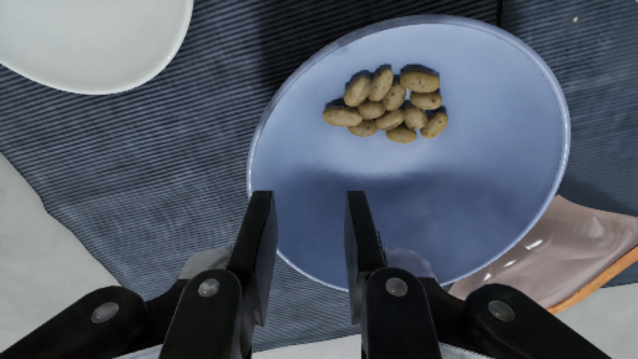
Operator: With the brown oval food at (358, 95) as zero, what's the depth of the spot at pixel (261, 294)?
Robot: About -102 mm.
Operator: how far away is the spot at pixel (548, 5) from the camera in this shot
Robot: It's 173 mm away.
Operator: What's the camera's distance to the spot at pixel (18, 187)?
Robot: About 230 mm from the camera.
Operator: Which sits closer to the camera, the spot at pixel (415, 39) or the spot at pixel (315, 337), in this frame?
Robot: The spot at pixel (415, 39) is nearer the lens.
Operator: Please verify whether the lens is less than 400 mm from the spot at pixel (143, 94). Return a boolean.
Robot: true
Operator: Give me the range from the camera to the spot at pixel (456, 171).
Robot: It's roughly 202 mm from the lens.
